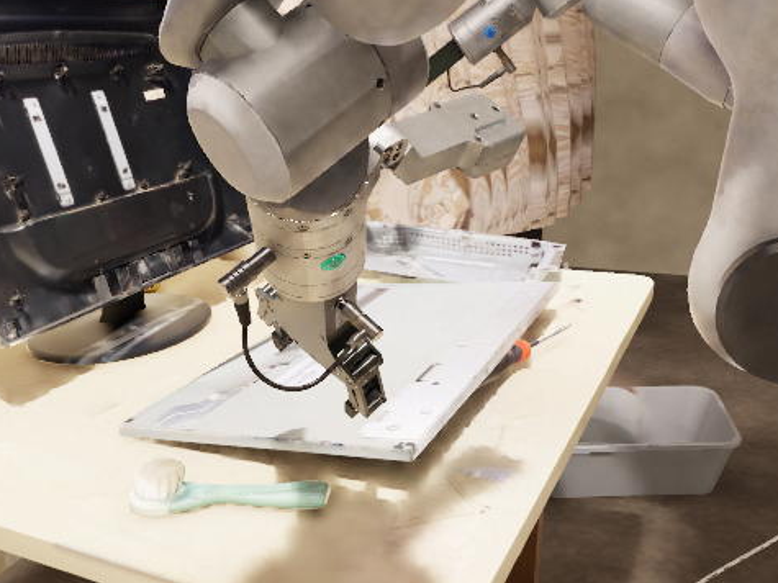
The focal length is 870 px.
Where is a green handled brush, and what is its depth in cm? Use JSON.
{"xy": [171, 488], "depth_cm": 60.8}
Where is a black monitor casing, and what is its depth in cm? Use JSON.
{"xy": [82, 241], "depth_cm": 85.2}
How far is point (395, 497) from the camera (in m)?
0.624
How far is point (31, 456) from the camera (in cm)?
70.0
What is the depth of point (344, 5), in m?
0.271
